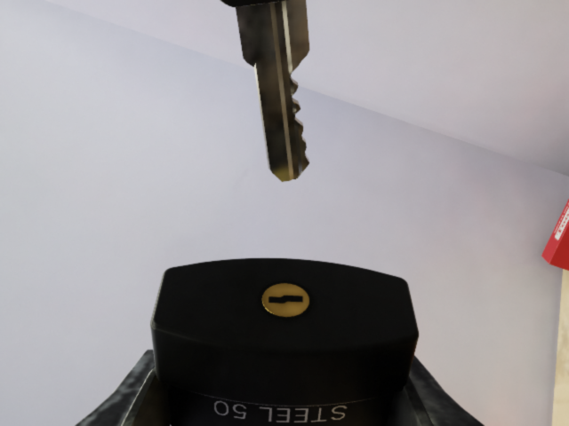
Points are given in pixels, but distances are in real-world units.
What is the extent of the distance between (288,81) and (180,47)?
0.81 m

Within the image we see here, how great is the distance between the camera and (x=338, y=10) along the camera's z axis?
28.88 inches

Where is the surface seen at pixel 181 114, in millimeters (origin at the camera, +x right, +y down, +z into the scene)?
(-138, -132, 815)

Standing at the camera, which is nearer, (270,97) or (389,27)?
(270,97)

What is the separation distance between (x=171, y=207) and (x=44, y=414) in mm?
271

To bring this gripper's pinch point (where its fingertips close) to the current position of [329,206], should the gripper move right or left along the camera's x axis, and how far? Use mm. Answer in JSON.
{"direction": "right", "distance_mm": 58}

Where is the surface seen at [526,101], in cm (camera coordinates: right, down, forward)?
(30.7, -14.1, 77.1)

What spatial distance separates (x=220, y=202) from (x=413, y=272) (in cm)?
25.8

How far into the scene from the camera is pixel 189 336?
124 millimetres

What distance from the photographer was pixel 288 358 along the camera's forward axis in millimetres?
123

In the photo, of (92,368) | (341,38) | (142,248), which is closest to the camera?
(92,368)

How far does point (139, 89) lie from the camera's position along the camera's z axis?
0.82 m

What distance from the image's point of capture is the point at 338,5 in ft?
2.39

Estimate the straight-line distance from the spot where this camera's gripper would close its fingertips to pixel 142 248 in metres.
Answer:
0.59

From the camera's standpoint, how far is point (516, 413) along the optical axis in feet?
2.30

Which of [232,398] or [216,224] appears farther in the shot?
[216,224]

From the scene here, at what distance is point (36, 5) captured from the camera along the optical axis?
86.1cm

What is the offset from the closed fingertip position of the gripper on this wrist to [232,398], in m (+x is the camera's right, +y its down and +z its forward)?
(-0.011, -0.008, -0.028)

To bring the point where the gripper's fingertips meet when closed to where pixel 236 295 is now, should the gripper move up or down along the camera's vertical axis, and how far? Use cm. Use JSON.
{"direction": "up", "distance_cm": 3.1}

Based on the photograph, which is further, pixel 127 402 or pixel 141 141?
pixel 141 141

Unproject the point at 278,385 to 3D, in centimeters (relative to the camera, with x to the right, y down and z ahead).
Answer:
(-0.1, 3.6, 12.8)

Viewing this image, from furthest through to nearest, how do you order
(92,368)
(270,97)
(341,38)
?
(341,38) > (92,368) > (270,97)

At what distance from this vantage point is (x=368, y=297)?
136mm

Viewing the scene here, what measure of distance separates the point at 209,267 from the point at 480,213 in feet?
2.40

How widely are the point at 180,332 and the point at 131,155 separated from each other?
681 millimetres

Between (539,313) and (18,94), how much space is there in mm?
723

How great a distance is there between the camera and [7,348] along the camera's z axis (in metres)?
0.65
